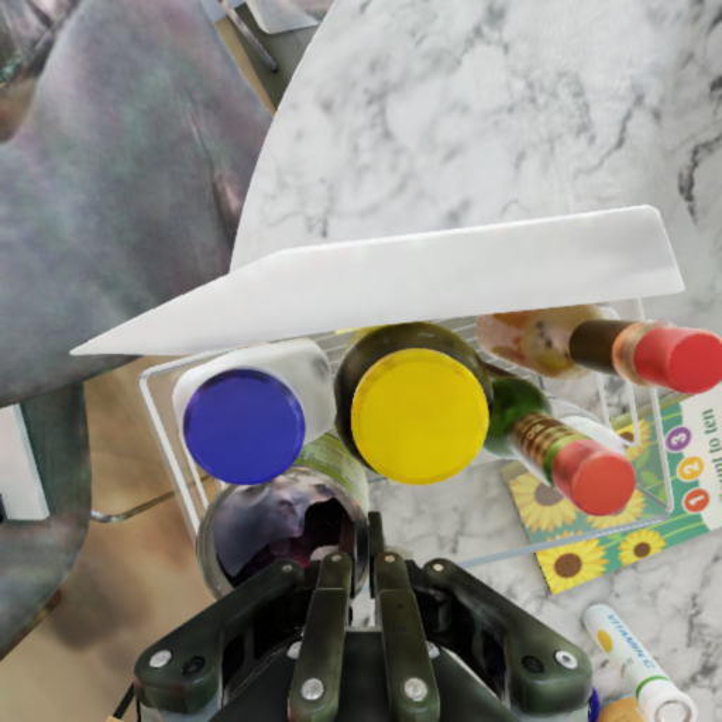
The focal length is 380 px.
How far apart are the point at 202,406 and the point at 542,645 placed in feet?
0.41

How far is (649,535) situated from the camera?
1.076 feet

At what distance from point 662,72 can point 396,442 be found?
0.35m

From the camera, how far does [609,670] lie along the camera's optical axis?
0.36 m

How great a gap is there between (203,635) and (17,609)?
68.5cm

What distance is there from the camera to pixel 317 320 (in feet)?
0.28

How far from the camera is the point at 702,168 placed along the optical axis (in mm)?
293

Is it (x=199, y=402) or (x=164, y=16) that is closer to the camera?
(x=199, y=402)

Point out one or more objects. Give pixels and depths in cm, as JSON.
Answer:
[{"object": "white paper bag", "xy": [632, 251], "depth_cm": 7.2}]

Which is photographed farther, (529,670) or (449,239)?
(529,670)

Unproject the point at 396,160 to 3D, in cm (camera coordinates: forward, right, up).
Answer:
(29.3, 2.8, 15.6)

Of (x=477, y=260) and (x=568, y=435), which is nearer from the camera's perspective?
(x=477, y=260)

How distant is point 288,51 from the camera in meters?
0.95

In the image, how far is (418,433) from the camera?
151mm

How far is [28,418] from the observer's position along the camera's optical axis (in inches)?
24.99

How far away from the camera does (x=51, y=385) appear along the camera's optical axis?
0.42 meters

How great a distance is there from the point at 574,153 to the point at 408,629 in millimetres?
336

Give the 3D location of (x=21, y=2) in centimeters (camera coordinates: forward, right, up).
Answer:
(53.0, -47.6, 50.3)
